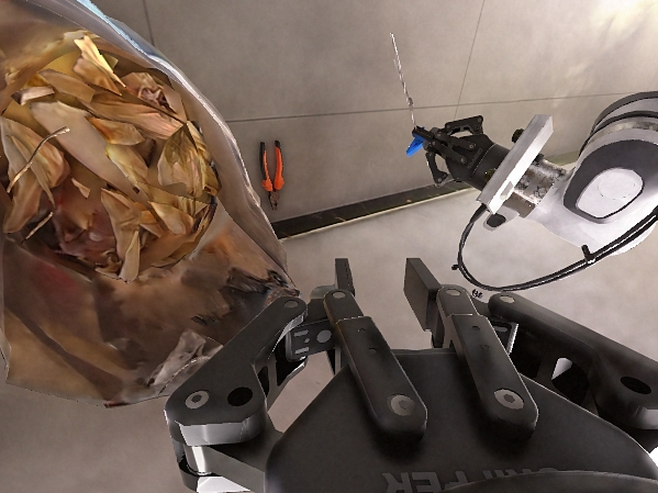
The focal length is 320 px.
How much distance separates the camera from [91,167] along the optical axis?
419mm

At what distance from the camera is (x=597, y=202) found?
39.6cm

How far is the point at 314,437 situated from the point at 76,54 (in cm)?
50.1

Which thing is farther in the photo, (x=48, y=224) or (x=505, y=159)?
(x=48, y=224)

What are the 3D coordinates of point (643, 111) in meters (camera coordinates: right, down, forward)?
(0.382, -0.164, 0.386)

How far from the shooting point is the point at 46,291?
0.414 meters

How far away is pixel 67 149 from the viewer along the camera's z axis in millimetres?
399

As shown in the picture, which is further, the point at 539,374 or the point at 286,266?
the point at 286,266

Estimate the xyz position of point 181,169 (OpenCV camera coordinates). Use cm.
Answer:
(-21.8, -11.3, 47.3)

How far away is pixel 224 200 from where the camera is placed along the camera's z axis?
53.7 centimetres

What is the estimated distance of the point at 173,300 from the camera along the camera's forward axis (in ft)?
1.640

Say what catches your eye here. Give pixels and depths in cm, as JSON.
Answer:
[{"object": "dry tan corn husks", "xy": [100, 242], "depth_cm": 47.1}, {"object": "broad pale corn husk", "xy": [85, 148], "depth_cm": 40.4}, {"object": "long corn husk", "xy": [167, 125], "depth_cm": 43.7}]

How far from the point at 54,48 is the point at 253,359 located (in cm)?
48.1

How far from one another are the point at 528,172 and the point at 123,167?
0.570 m

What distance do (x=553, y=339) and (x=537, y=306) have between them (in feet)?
0.049

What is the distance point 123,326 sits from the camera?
439 millimetres

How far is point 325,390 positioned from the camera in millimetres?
83

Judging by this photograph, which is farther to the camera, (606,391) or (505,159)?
(505,159)
